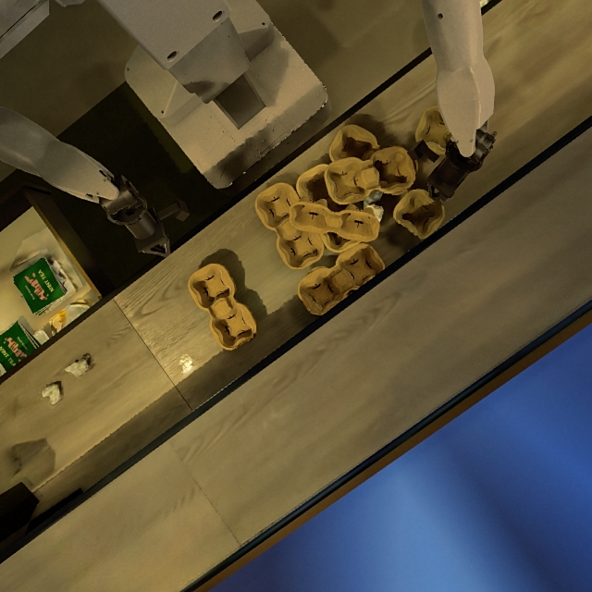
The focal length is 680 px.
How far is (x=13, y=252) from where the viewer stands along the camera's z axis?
2.00 meters

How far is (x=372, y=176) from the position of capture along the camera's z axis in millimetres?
1624

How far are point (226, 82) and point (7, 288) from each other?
87.5 cm

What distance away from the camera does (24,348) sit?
1957mm

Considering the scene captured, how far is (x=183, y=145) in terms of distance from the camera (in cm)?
230.3

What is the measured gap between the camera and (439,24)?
126.6 centimetres

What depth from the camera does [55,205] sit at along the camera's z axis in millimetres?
1974

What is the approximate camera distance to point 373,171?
1.63m

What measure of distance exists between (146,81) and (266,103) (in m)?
0.39

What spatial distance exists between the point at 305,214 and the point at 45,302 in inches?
32.08

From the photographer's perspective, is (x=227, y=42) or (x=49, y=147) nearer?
(x=49, y=147)

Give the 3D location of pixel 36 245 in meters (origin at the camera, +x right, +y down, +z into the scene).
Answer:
(-0.750, -0.146, 1.969)

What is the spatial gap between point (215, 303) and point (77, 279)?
0.51 meters

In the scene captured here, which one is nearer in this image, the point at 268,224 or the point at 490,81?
the point at 490,81

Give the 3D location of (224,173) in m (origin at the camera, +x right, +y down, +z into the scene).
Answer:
(-0.241, -0.412, 2.289)

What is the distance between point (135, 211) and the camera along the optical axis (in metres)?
1.46

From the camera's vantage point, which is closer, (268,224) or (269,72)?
(268,224)
